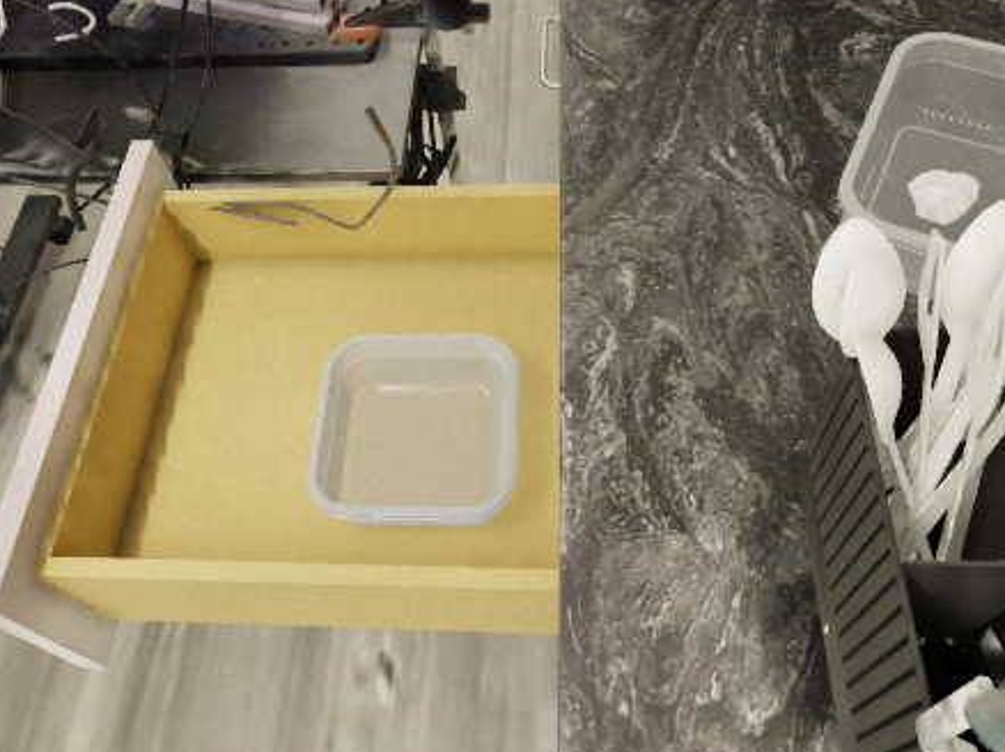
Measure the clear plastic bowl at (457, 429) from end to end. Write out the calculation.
Physical size ~ 14.9 cm
Opposite edges: (314, 429), (518, 429)
Size in the image = 518 - 314 = 204 px
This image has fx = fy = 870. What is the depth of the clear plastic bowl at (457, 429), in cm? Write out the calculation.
Distance from the camera = focal length * physical size / size in the image = 870 * 14.9 / 204 = 63.5 cm
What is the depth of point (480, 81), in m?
1.964
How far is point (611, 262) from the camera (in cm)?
57.9
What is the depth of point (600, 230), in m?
0.594
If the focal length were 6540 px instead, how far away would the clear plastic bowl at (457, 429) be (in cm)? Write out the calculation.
Distance from the camera = focal length * physical size / size in the image = 6540 * 14.9 / 204 = 477.7 cm
